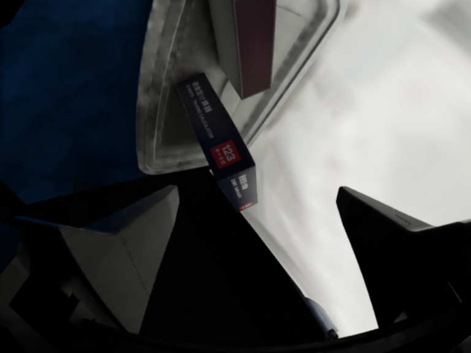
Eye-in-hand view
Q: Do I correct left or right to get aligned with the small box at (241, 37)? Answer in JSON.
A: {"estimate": "left"}
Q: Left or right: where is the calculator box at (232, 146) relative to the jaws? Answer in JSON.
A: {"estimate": "left"}
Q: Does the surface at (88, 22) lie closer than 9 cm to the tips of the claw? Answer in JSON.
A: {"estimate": false}
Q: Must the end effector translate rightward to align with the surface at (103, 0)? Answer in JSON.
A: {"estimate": false}
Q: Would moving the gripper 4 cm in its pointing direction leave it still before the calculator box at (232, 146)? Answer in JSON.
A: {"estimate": true}
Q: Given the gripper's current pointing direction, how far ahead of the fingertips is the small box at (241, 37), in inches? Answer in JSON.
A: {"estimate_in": 3.3}
